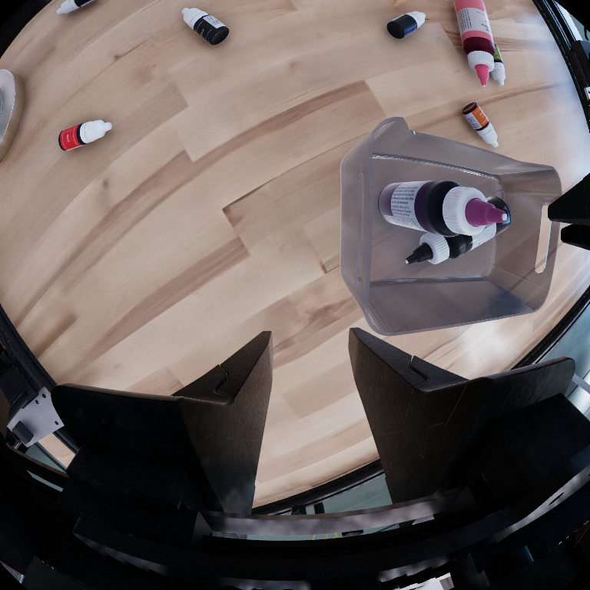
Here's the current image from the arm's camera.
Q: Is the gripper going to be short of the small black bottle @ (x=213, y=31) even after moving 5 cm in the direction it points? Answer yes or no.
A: yes
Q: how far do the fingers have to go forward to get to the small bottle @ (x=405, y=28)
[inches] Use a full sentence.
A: Counting only the direction the gripper points, the small bottle @ (x=405, y=28) is ahead of the jaw tips by 4 in.
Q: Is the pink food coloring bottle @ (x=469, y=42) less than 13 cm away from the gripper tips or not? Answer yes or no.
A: no
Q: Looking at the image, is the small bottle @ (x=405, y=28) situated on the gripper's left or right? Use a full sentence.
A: The small bottle @ (x=405, y=28) is positioned to the gripper's right.
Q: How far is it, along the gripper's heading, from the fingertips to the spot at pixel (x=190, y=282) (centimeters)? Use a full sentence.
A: The forward offset of the spot at pixel (x=190, y=282) from the gripper's fingertips along the gripper's axis is 11 cm.
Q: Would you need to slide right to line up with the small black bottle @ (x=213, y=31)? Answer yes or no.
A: no
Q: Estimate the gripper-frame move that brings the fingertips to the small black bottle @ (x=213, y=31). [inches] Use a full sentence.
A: Using the gripper's own axes, the move from the fingertips to the small black bottle @ (x=213, y=31) is 3 in to the left, 8 in up and 4 in forward.
